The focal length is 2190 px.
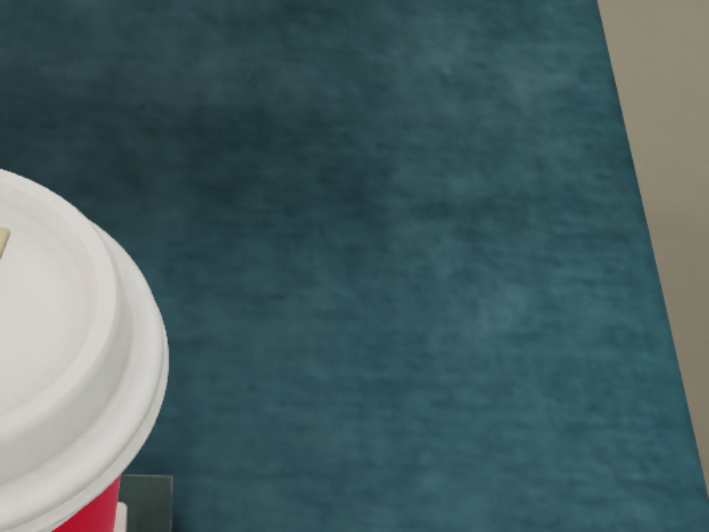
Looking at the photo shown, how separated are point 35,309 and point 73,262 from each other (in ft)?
0.040

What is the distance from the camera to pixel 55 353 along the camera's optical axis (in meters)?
0.364

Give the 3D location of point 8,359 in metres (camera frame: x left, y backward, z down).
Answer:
(0.057, -0.362, 0.016)

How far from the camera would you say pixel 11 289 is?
37.3cm

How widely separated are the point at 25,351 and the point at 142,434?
24 mm

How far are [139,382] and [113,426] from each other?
11mm

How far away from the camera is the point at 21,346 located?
36.4 cm

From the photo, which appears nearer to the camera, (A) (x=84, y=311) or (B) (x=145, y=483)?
(A) (x=84, y=311)

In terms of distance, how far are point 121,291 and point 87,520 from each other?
0.134ft

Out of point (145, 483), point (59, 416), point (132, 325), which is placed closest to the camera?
point (59, 416)

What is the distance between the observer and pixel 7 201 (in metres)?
0.386

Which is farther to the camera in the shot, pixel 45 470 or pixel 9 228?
pixel 9 228

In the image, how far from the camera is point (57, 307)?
14.60 inches

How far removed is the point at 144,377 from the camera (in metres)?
0.369

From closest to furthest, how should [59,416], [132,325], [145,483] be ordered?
[59,416]
[132,325]
[145,483]

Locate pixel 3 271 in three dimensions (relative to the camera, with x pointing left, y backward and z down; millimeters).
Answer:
(60, -376, 1)

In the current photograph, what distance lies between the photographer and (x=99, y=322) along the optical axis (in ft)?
1.191

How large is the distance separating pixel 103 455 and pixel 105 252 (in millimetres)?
38

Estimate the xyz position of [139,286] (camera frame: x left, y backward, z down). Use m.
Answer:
(0.038, -0.384, 0.004)

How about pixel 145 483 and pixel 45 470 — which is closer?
pixel 45 470

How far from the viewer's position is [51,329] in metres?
0.367

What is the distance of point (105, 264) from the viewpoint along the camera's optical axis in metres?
0.373

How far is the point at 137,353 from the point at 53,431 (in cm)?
2.7
